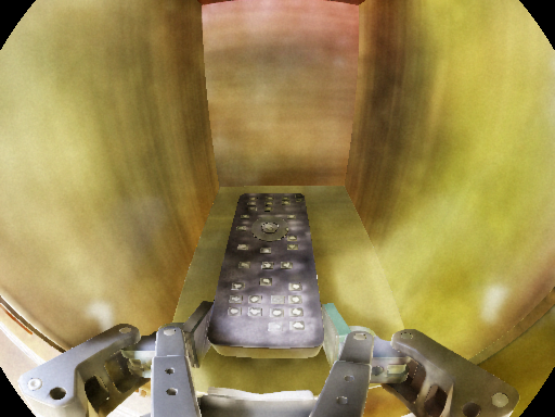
[request] what is distance of the remote control at pixel (263, 301) to the camera
Report lengths in millimetres.
[reply] 109 mm
[request] How far does the camera sit from the point at (364, 333) (millimetres)?
[reply] 73 mm
[request] I'd like the distance from the camera to the point at (440, 321). Report lengths in millimetres.
[reply] 85 mm
